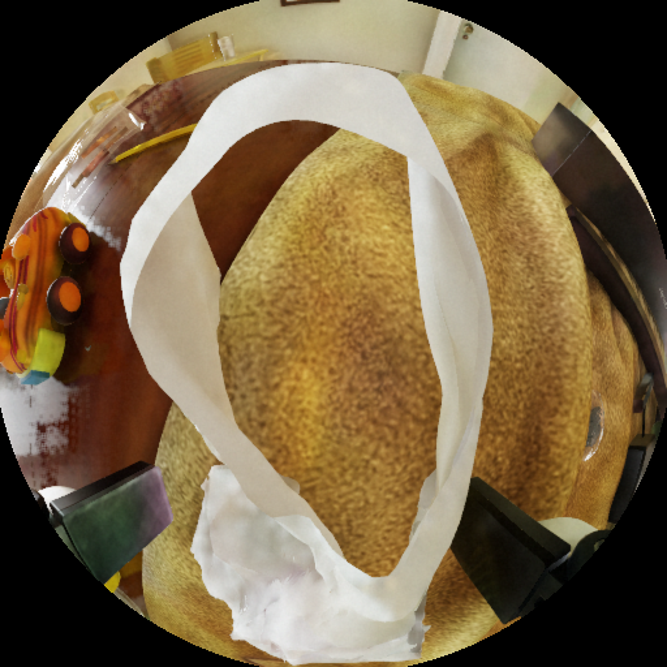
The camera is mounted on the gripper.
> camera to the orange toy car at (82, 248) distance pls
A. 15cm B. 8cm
B
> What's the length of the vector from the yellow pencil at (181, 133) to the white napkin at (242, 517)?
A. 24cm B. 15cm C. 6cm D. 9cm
A
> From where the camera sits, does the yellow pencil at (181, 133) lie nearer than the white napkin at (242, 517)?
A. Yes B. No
B
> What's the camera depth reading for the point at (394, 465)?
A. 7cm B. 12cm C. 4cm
A
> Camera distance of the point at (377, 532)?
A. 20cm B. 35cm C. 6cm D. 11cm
C
